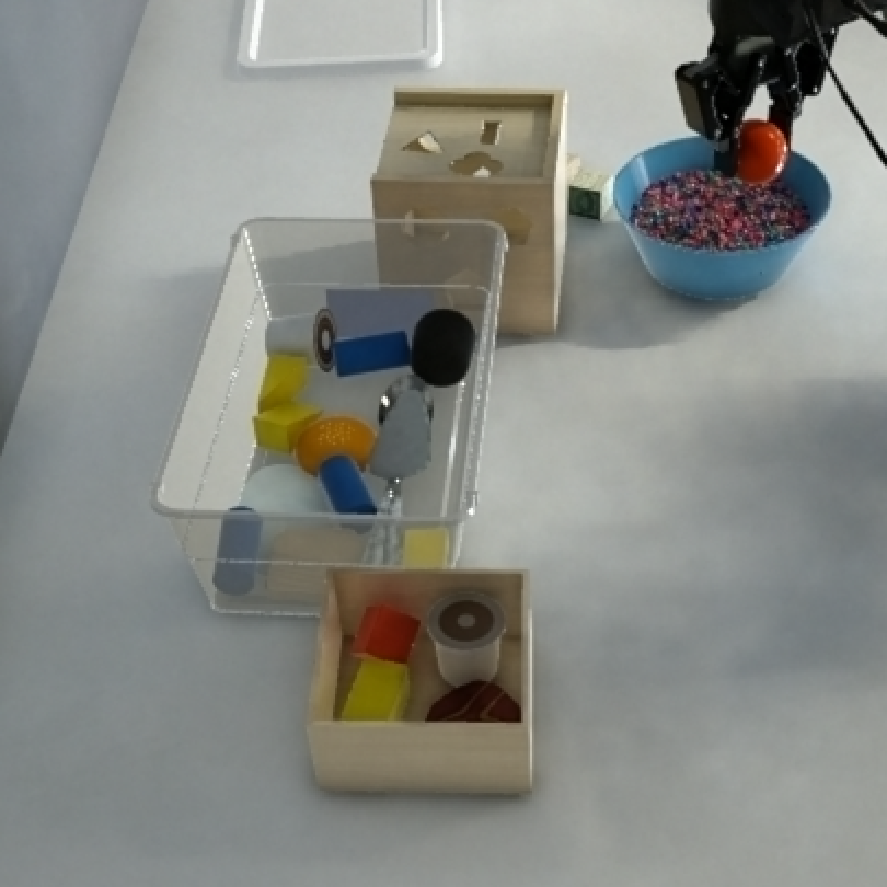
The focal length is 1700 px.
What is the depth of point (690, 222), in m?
1.394
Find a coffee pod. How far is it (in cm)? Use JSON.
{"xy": [474, 634], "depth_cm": 106.0}
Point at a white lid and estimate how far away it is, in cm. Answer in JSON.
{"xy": [349, 9], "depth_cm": 179.5}
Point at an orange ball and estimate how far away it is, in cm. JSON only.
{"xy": [756, 150], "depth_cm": 131.0}
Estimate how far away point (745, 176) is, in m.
1.325
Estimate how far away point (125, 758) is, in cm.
106.5
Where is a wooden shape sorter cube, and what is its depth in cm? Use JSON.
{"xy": [425, 174], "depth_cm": 130.9}
